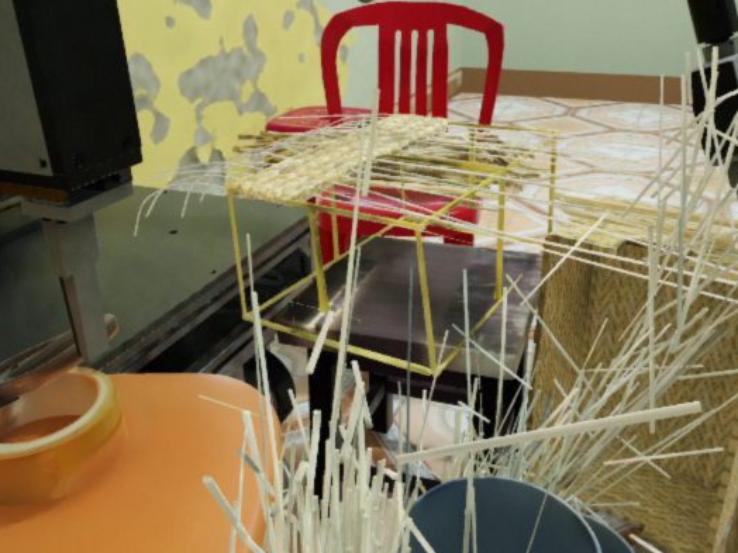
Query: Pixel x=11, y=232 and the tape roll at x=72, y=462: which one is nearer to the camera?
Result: tape roll at x=72, y=462
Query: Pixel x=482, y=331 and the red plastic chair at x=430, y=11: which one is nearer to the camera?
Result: pixel x=482, y=331
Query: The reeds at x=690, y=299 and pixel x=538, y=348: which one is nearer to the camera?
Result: reeds at x=690, y=299
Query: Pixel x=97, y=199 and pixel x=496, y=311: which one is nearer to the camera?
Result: pixel x=97, y=199
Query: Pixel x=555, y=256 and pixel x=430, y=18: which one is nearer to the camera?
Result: pixel x=555, y=256
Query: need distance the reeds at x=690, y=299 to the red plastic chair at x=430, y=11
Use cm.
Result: 112.4
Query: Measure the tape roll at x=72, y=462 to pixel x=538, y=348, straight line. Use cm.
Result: 63.9
